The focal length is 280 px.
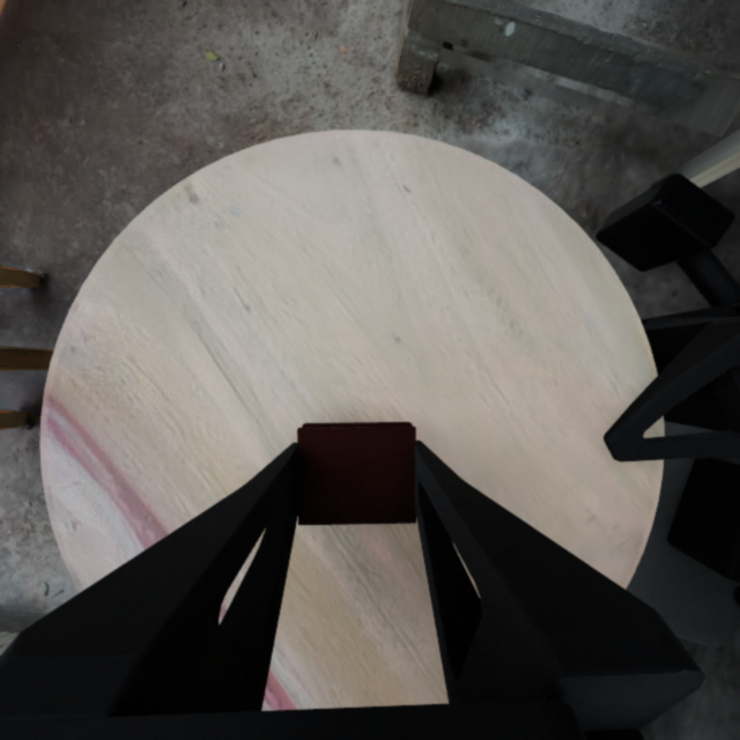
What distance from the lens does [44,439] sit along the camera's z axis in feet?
0.46

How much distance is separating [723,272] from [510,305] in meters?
0.14

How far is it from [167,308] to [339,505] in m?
0.12

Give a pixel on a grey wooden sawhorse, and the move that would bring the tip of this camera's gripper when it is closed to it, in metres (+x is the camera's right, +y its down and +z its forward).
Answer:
[713,101], offset (0.620, -0.513, 0.394)

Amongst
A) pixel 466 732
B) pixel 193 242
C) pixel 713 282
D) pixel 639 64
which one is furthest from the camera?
pixel 639 64

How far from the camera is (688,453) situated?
137 mm

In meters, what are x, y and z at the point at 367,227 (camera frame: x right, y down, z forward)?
(-0.001, -0.071, 0.141)

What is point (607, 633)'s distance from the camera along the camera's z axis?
3.7cm

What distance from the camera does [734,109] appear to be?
50.9 centimetres

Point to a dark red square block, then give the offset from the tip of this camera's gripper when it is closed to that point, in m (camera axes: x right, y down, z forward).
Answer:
(359,487), offset (0.001, 0.010, -0.007)

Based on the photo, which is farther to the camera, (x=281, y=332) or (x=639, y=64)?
(x=639, y=64)

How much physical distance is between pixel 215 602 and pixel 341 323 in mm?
112

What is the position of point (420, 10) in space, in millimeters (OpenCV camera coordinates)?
(86, -615, 486)

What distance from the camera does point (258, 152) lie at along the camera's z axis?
139 mm

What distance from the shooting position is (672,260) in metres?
0.17

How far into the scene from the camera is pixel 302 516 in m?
0.10

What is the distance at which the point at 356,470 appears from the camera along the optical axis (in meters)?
0.10

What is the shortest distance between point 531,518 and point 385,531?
7.5 cm
